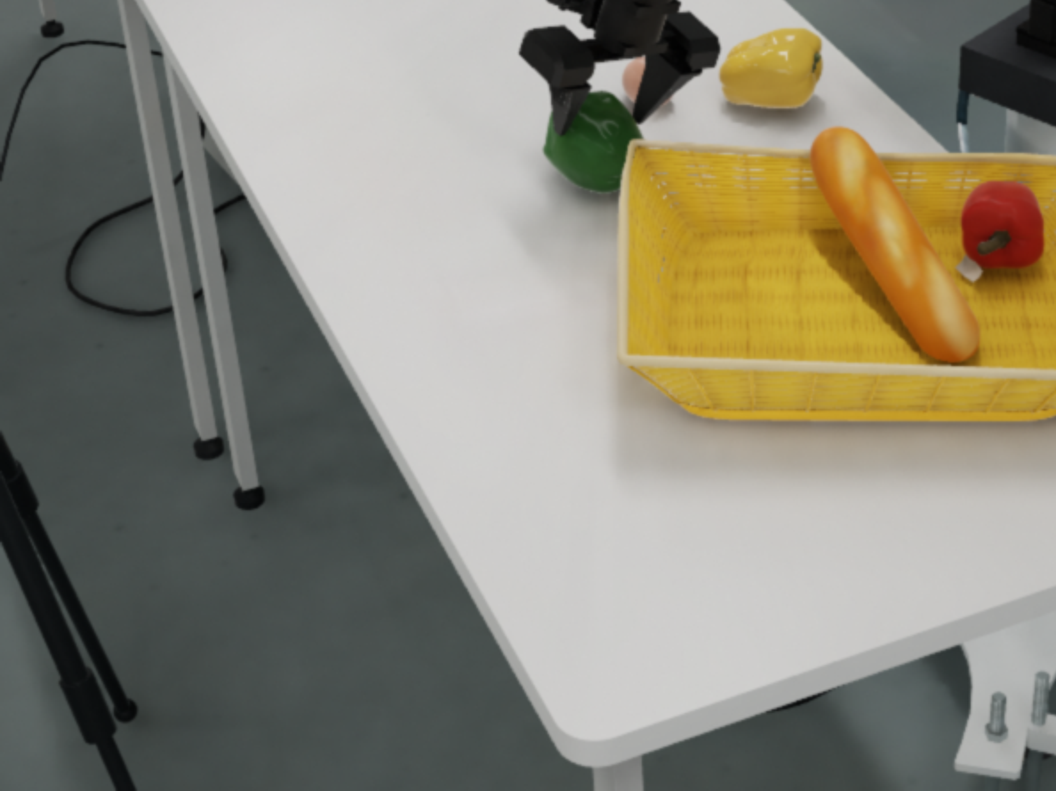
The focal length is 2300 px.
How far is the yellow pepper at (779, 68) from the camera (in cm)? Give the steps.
Real size ≈ 9.7 cm
Endpoints: (720, 68), (823, 68)
Apparent size = 823 − 720 = 103 px
Depth = focal length × real size ÷ apparent size = 2300 × 9.7 ÷ 103 = 216.6 cm
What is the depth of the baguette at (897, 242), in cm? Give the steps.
Real size ≈ 5.3 cm
Endpoints: (865, 262), (920, 229)
Apparent size = √((920 − 865)² + (262 − 229)²) = 64 px
Depth = focal length × real size ÷ apparent size = 2300 × 5.3 ÷ 64 = 190.5 cm
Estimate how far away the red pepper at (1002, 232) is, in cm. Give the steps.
Real size ≈ 7.2 cm
Endpoints: (1002, 181), (1002, 267)
Apparent size = 267 − 181 = 86 px
Depth = focal length × real size ÷ apparent size = 2300 × 7.2 ÷ 86 = 192.6 cm
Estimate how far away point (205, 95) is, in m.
2.247
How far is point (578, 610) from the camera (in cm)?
162.5
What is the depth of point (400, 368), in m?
1.867
